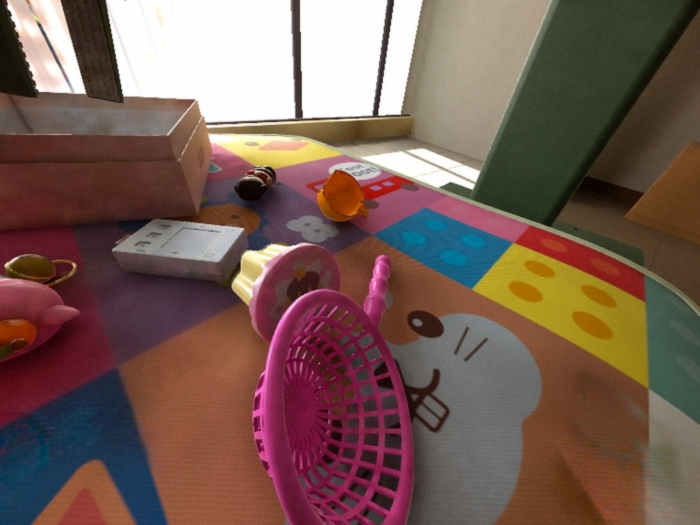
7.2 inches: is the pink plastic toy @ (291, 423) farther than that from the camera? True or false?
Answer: false
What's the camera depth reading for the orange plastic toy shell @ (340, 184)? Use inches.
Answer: 10.7 inches
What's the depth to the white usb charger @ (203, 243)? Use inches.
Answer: 7.1 inches
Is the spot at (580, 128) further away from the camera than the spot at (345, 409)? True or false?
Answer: true
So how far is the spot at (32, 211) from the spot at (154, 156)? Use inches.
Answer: 4.1 inches
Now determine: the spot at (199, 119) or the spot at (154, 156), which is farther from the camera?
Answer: the spot at (199, 119)
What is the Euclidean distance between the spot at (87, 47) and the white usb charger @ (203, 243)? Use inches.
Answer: 6.9 inches
